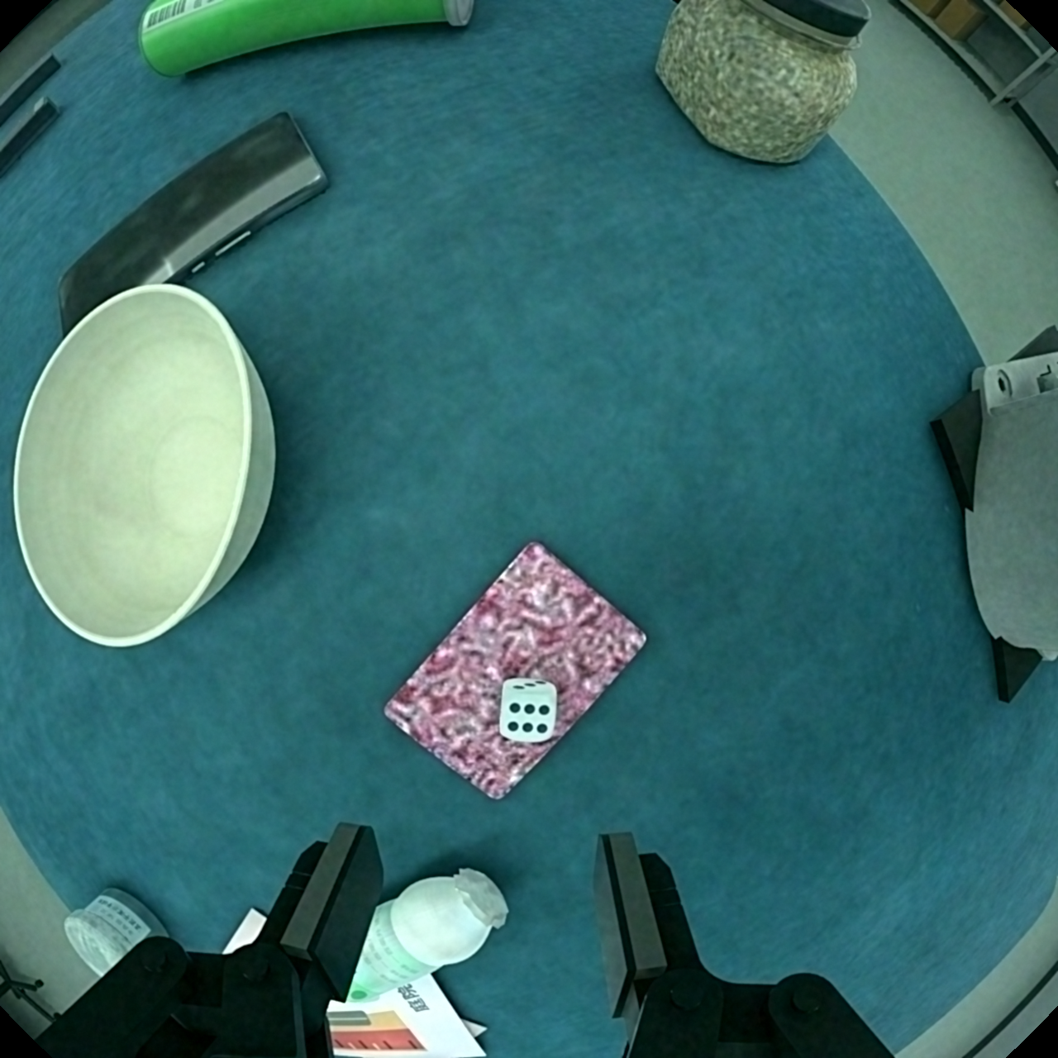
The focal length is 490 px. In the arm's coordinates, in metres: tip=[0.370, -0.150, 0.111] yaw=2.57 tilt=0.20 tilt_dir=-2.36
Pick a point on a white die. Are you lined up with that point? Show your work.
White die: pixel (521, 713)
Spot straight below the gripper: (492, 739)
Error right in the picture ≈ 0.009 m
Error up in the picture ≈ 0.017 m
Picture right, in the arm's axes = (cos(yaw), sin(yaw)) = (cos(2.57), sin(2.57)) = (-0.841, 0.541)
Picture up, in the arm's axes = (-sin(yaw), cos(yaw)) = (-0.541, -0.841)
Move = error right * picture right + error up * picture up = 0.009 * (-0.841, 0.541) + 0.017 * (-0.541, -0.841) = (-0.017, -0.009) m
New position = tip + move = (0.370, -0.150) + (-0.017, -0.009) = (0.353, -0.159) m
Length of the move = sqrt((-0.017)^2 + (-0.009)^2) = 0.019 m
Lined up (within 0.02 m)? 0.019 < 0.02, so yes
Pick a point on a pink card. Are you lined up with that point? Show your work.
Pink card: pixel (545, 614)
Spot straight below the gripper: (492, 739)
Error right in the picture ≈ 0.019 m
Error up in the picture ≈ 0.047 m
Picture right, in the arm's axes = (cos(yaw), sin(yaw)) = (cos(2.57), sin(2.57)) = (-0.841, 0.541)
Picture up, in the arm's axes = (-sin(yaw), cos(yaw)) = (-0.541, -0.841)
Move = error right * picture right + error up * picture up = 0.019 * (-0.841, 0.541) + 0.047 * (-0.541, -0.841) = (-0.041, -0.029) m
New position = tip + move = (0.370, -0.150) + (-0.041, -0.029) = (0.329, -0.179) m
Length of the move = sqrt((-0.041)^2 + (-0.029)^2) = 0.050 m
Lined up (within 0.02 m)? 0.050 >= 0.02, so no
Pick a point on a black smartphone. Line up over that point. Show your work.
Black smartphone: pixel (222, 197)
Spot straight below the gripper: (492, 739)
Error right in the picture ≈ -0.129 m
Error up in the picture ≈ 0.230 m
Picture right, in the arm's axes = (cos(yaw), sin(yaw)) = (cos(2.57), sin(2.57)) = (-0.841, 0.541)
Picture up, in the arm's axes = (-sin(yaw), cos(yaw)) = (-0.541, -0.841)
Move = error right * picture right + error up * picture up = -0.129 * (-0.841, 0.541) + 0.230 * (-0.541, -0.841) = (-0.016, -0.263) m
New position = tip + move = (0.370, -0.150) + (-0.016, -0.263) = (0.354, -0.413) m
Length of the move = sqrt((-0.016)^2 + (-0.263)^2) = 0.263 m
Already lined up (within 0.02 m)? 0.263 >= 0.02, so no
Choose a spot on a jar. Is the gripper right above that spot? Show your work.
Jar: pixel (798, 68)
Spot straight below the gripper: (492, 739)
Error right in the picture ≈ 0.122 m
Error up in the picture ≈ 0.264 m
Picture right, in the arm's axes = (cos(yaw), sin(yaw)) = (cos(2.57), sin(2.57)) = (-0.841, 0.541)
Picture up, in the arm's axes = (-sin(yaw), cos(yaw)) = (-0.541, -0.841)
Move = error right * picture right + error up * picture up = 0.122 * (-0.841, 0.541) + 0.264 * (-0.541, -0.841) = (-0.245, -0.156) m
New position = tip + move = (0.370, -0.150) + (-0.245, -0.156) = (0.125, -0.306) m
Length of the move = sqrt((-0.245)^2 + (-0.156)^2) = 0.290 m
Lined up (within 0.02 m)? 0.290 >= 0.02, so no
